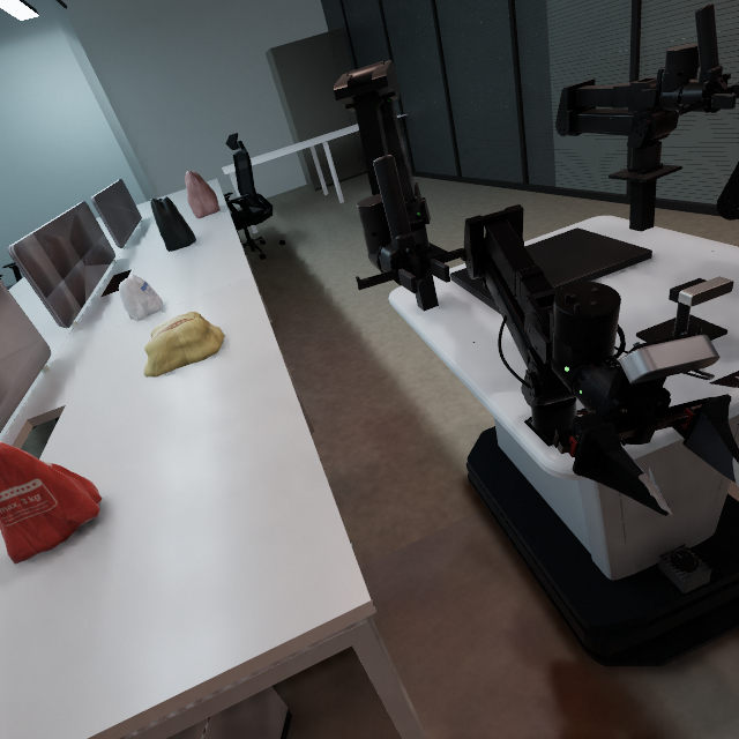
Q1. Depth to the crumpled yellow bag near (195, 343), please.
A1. Around 1.193 meters.

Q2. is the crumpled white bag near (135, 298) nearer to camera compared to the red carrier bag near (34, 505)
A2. No.

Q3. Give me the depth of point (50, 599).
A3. Around 0.657 meters.

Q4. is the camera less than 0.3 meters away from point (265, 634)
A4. No.

